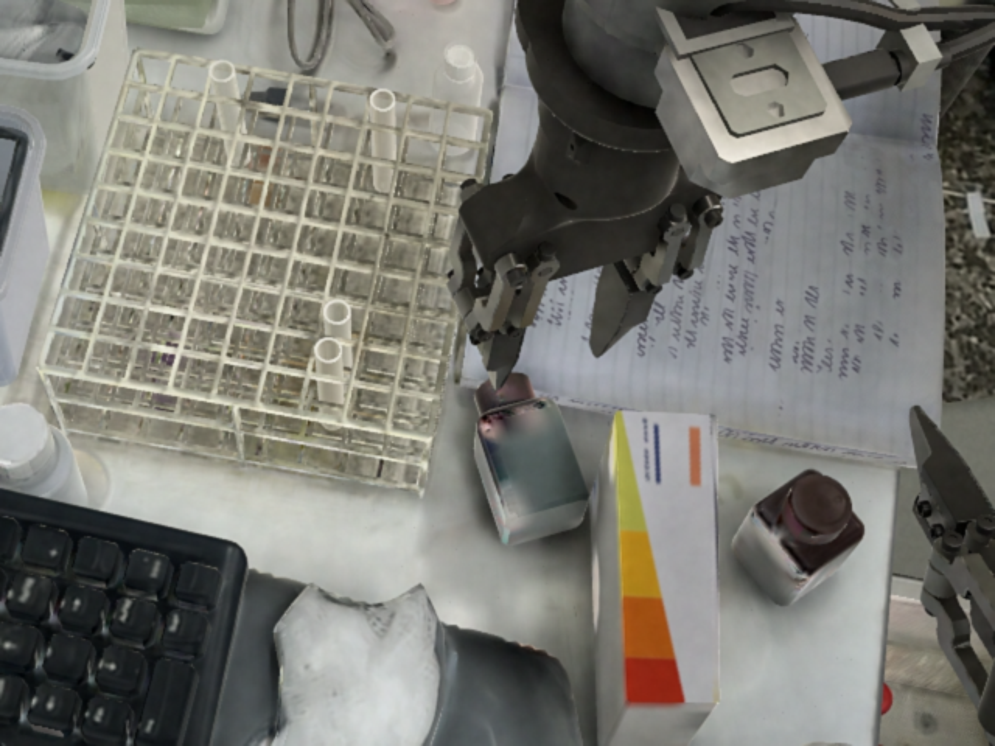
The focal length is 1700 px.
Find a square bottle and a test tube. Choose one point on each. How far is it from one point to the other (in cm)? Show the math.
Square bottle: at (518, 462), depth ≈ 74.9 cm
Test tube: at (328, 348), depth ≈ 72.7 cm
Gap across the image ≈ 9.5 cm
Depth gap = 74.9 - 72.7 = 2.2 cm
Straight-line distance = sqrt(gap across the image^2 + depth gap^2) = sqrt(9.5^2 + 2.2^2) = 9.8 cm
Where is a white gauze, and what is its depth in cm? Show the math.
Pixel: (387, 703)
Edges: (278, 664), (444, 664)
Size in the image = 444 - 278 = 166 px
Actual size ≈ 6.2 cm
Depth = focal length * actual size / size in the image = 1700 * 6.2 / 166 = 63.5 cm
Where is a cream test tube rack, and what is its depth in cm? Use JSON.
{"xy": [288, 235], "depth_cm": 83.0}
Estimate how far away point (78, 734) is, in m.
0.608
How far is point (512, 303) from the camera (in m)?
0.613
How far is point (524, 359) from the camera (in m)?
0.796
